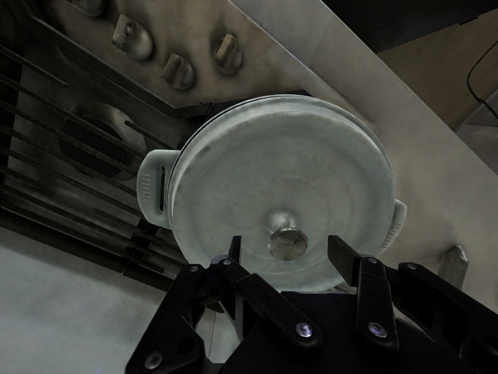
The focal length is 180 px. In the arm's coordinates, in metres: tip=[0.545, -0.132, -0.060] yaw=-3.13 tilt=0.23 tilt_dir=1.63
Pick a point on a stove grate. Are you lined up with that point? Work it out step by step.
Stove grate: at (20, 15)
Going straight down, the gripper lands at: (280, 231)
Error right in the picture ≈ -0.297 m
Error up in the picture ≈ 0.206 m
Picture right, in the arm's axes = (cos(yaw), sin(yaw)) = (cos(-3.13), sin(-3.13)) = (-1.000, -0.012)
Picture up, in the arm's axes = (-sin(yaw), cos(yaw)) = (0.012, -1.000)
Move = error right * picture right + error up * picture up = -0.297 * (-1.000, -0.012) + 0.206 * (0.012, -1.000) = (0.299, -0.202) m
Goal = tip + move = (0.545, -0.132) + (0.299, -0.202) = (0.844, -0.334) m
Distance to move = sqrt(0.299^2 + (-0.202)^2) = 0.361 m
Lined up (within 0.02 m)? 0.361 >= 0.02, so no
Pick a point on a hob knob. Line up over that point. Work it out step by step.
Hob knob: at (227, 46)
Going straight down, the gripper lands at: (280, 231)
Error right in the picture ≈ -0.057 m
Error up in the picture ≈ 0.179 m
Picture right, in the arm's axes = (cos(yaw), sin(yaw)) = (cos(-3.13), sin(-3.13)) = (-1.000, -0.012)
Picture up, in the arm's axes = (-sin(yaw), cos(yaw)) = (0.012, -1.000)
Move = error right * picture right + error up * picture up = -0.057 * (-1.000, -0.012) + 0.179 * (0.012, -1.000) = (0.059, -0.178) m
Goal = tip + move = (0.545, -0.132) + (0.059, -0.178) = (0.604, -0.310) m
Distance to move = sqrt(0.059^2 + (-0.178)^2) = 0.188 m
Lined up to begin with (within 0.02 m)? 0.188 >= 0.02, so no
